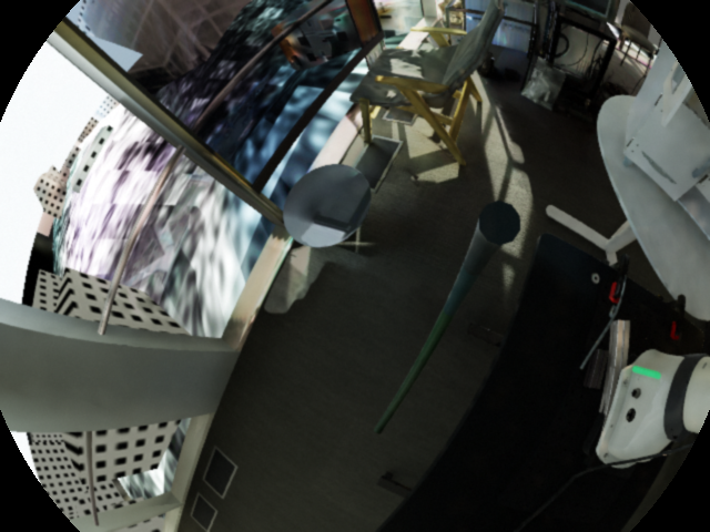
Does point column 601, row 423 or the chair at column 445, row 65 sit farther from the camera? chair at column 445, row 65
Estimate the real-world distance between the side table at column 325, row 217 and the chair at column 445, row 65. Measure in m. 1.26
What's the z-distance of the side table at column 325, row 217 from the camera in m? 1.18
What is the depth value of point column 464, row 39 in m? 1.04
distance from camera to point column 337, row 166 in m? 1.24
